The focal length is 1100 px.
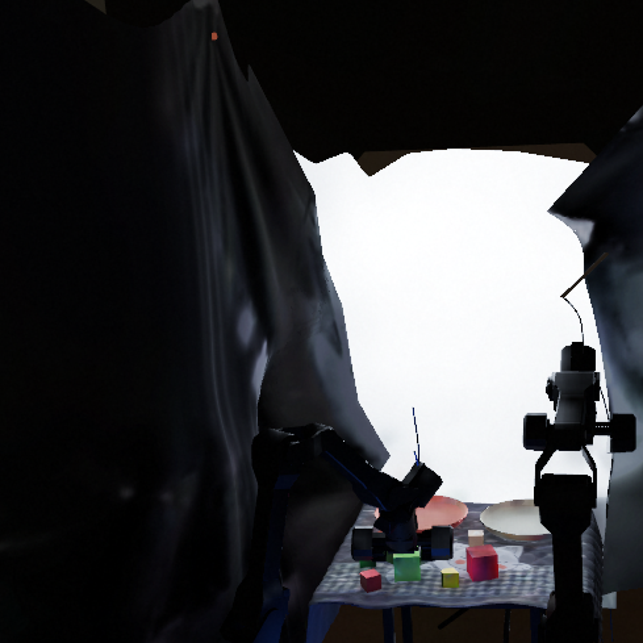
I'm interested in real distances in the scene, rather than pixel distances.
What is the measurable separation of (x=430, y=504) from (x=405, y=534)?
1.550 ft

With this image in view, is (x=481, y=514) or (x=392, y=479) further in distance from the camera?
(x=481, y=514)

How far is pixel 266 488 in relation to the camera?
1.705 metres

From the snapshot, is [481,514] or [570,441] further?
[481,514]

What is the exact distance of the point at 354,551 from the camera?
1.978 metres

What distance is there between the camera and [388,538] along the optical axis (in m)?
1.932

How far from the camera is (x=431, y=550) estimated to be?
6.417ft

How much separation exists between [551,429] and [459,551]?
0.714m

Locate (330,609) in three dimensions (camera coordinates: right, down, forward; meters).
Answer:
(0.018, 0.583, 2.193)

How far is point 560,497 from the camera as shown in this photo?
1.432 m

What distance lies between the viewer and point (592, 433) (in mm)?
1766

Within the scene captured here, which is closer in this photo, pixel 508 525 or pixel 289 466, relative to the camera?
pixel 289 466

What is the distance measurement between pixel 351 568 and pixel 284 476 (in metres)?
0.489

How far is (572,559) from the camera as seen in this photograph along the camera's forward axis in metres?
1.495

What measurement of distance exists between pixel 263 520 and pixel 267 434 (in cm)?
13.4

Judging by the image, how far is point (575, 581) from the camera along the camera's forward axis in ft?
4.975

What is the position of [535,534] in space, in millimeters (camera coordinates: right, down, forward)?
(435, 433, 2187)

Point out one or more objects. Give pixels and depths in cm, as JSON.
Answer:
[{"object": "red cube", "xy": [481, 571], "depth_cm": 199.8}]
